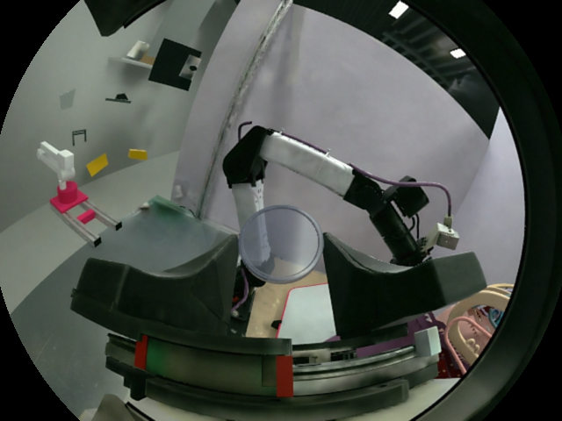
What is the distance between the camera and the pink hanger near (450, 324)?
Answer: 127 mm
Where along the depth axis is the point at (432, 242), counting from the camera?
Answer: 279 mm
Is the point at (363, 54) out past 300 mm from the camera?
Answer: yes
Is the point at (454, 344) nearer the camera than the point at (344, 311), or is it the reverse?
Answer: the point at (344, 311)
Estimate the distance from the camera to the point at (387, 110).
Answer: 570 mm
Farther one, the point at (411, 195) or the point at (364, 52)?
Answer: the point at (364, 52)
